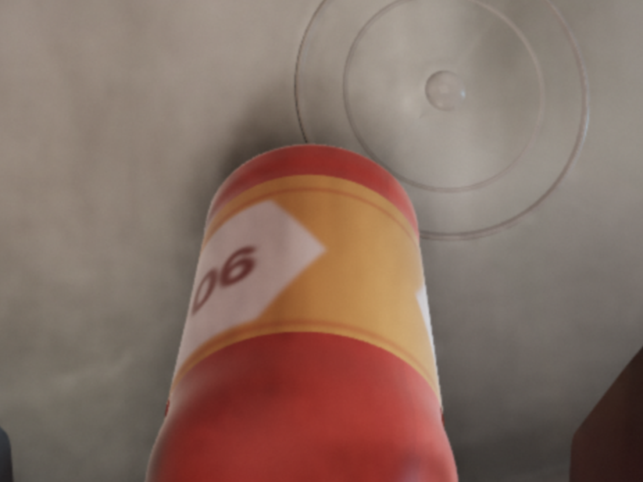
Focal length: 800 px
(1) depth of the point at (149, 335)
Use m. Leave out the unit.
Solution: 0.138
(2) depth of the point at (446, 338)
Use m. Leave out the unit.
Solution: 0.144
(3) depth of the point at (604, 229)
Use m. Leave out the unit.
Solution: 0.150
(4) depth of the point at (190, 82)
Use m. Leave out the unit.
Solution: 0.144
